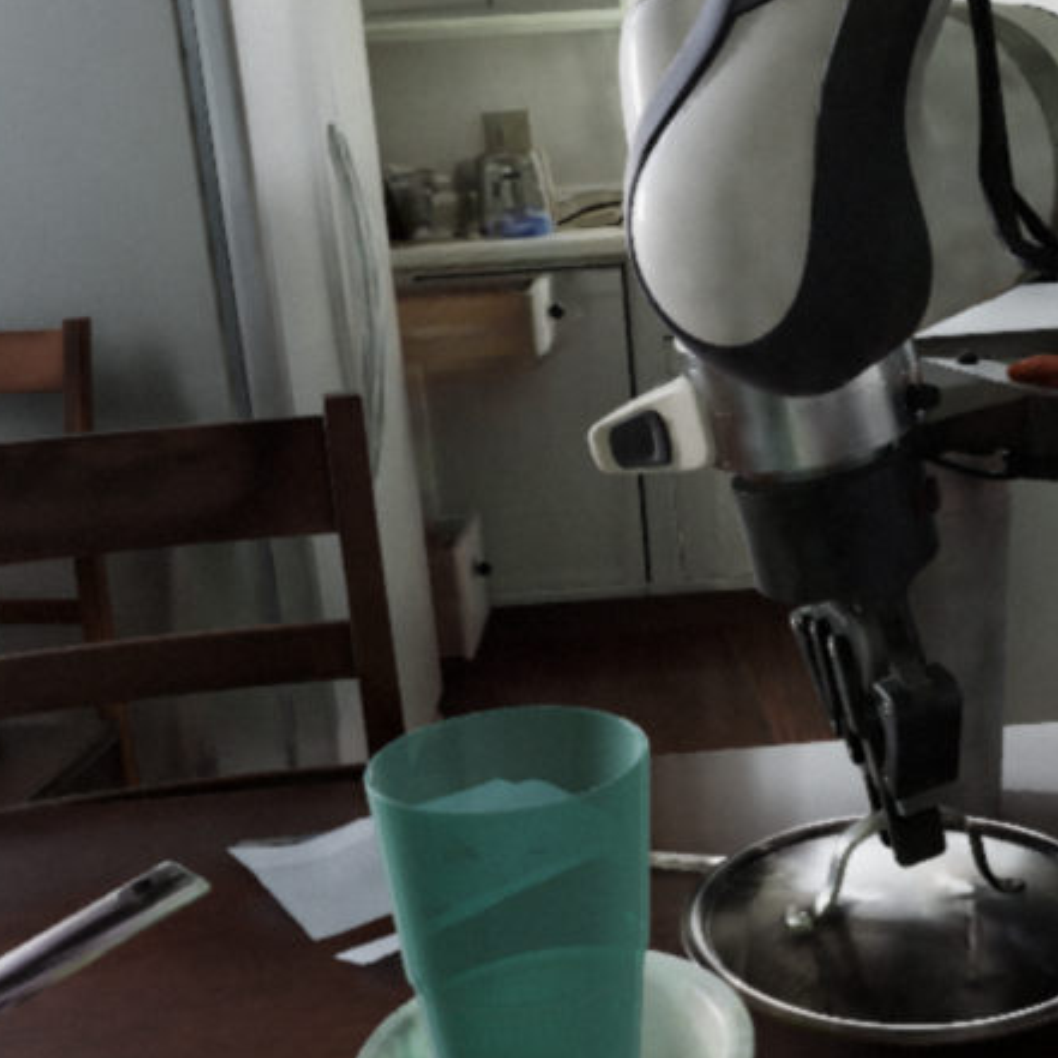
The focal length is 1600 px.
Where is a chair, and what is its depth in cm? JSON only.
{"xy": [149, 505], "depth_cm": 101.7}
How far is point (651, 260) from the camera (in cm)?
45.9
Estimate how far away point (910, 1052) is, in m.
0.622
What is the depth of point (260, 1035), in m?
0.665
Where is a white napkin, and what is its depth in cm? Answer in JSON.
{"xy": [346, 881], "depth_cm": 78.7}
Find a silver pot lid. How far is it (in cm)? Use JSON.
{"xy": [869, 953], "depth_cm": 64.1}
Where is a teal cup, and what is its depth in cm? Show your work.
Position in the image: (538, 1006)
Endpoints: (394, 914), (650, 914)
Apparent span = 650 - 394 = 256 px
Physical span ≈ 7.9 cm
Distance from the camera = focal length * physical span / apparent span = 1600 * 7.9 / 256 = 49.4 cm
